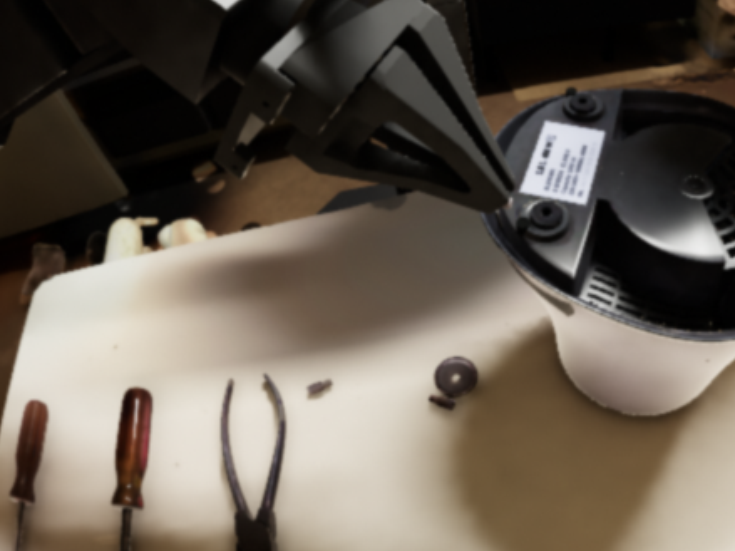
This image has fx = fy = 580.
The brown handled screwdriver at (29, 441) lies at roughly 411 mm from the camera.
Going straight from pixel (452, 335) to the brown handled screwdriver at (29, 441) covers 358 mm.
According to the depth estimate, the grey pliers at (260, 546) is 339 mm from the camera.
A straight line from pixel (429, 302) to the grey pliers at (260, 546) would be 216 mm long.
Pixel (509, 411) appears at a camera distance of 370 mm.
